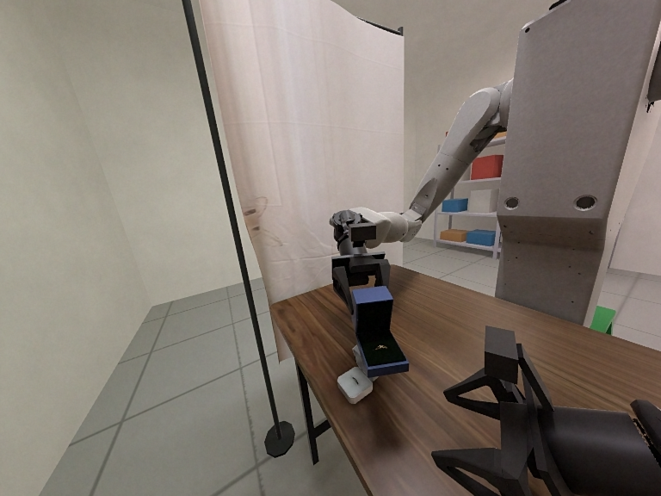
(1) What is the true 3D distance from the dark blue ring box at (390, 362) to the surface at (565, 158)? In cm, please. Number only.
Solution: 56.6
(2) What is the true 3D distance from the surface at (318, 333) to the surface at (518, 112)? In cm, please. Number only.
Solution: 72.6
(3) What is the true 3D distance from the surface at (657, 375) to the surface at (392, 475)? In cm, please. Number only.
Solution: 49.9
